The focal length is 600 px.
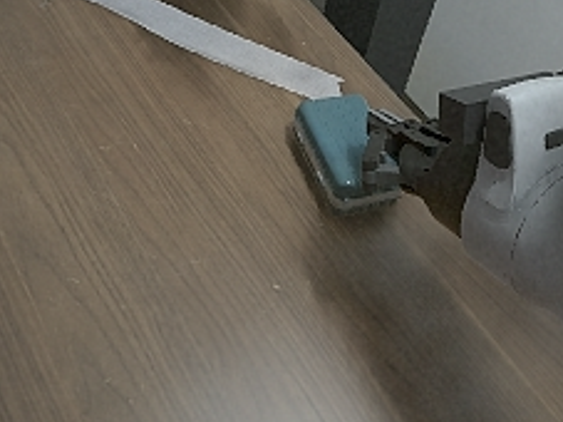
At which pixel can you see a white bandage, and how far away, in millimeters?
(197, 35), 686 millimeters

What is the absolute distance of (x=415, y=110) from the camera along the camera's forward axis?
195.9cm

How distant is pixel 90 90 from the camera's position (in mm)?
618

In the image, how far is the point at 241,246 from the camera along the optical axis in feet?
1.730

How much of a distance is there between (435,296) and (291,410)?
0.152 metres

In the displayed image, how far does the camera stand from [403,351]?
48.1cm

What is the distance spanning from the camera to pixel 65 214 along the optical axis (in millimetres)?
532

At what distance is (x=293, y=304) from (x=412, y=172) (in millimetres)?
157

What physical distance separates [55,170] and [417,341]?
329 mm

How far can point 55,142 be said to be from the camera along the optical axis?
22.66 inches

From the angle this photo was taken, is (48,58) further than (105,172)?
Yes

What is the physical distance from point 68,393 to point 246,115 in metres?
0.290

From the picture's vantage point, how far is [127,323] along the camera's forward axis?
18.91 inches

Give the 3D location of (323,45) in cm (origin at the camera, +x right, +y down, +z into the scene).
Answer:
(5.4, -19.6, 70.7)

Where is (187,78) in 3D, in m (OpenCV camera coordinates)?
(-0.088, -0.138, 0.645)

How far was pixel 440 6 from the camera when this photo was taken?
1637 mm
